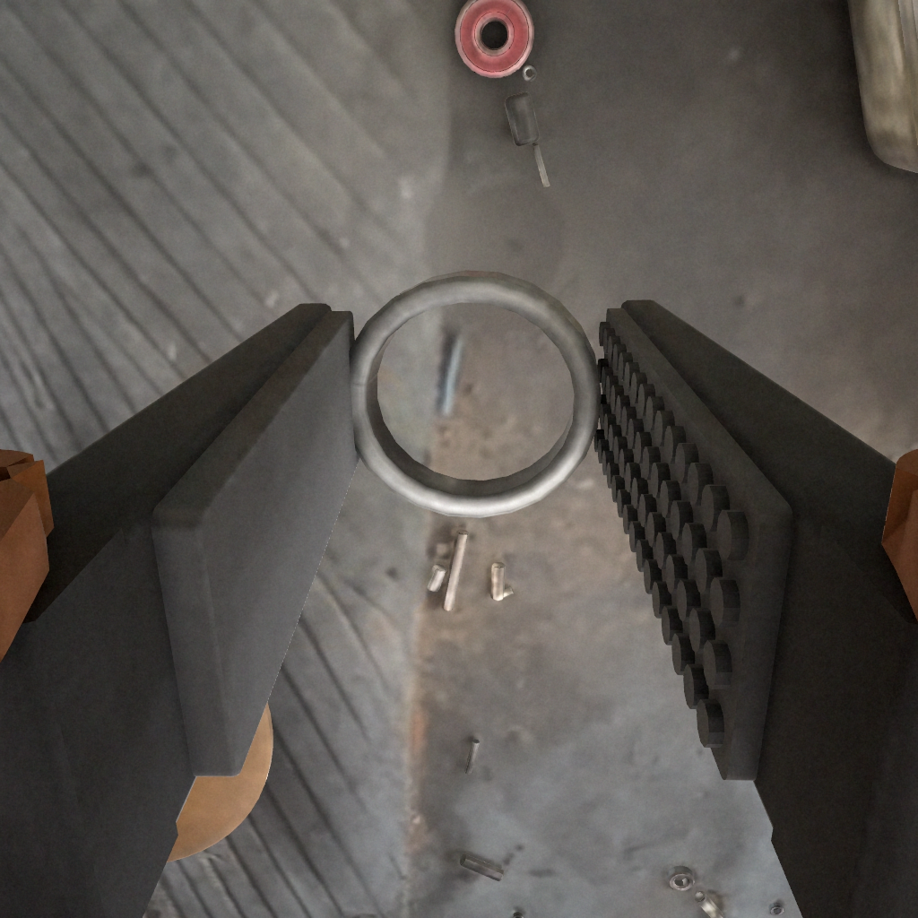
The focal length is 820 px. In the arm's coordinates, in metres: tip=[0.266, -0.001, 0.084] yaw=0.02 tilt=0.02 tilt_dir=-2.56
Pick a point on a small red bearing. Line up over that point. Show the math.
Small red bearing: pixel (467, 19)
Where the gripper would land: (487, 254)
Error right in the picture ≈ -0.004 m
Error up in the picture ≈ 0.056 m
Picture right, in the arm's axes = (cos(yaw), sin(yaw)) = (cos(0.02), sin(0.02)) = (1.000, 0.020)
Picture up, in the arm's axes = (-sin(yaw), cos(yaw)) = (-0.020, 1.000)
Move = error right · picture right + error up · picture up = -0.004 · (1.000, 0.020) + 0.056 · (-0.020, 1.000) = (-0.005, 0.056) m
Goal = tip + move = (0.266, -0.001) + (-0.005, 0.056) = (0.261, 0.055) m
Distance to move = √((-0.005)² + 0.056²) = 0.056 m
Already lined up (within 0.02 m)? 0.056 ≥ 0.02, so no
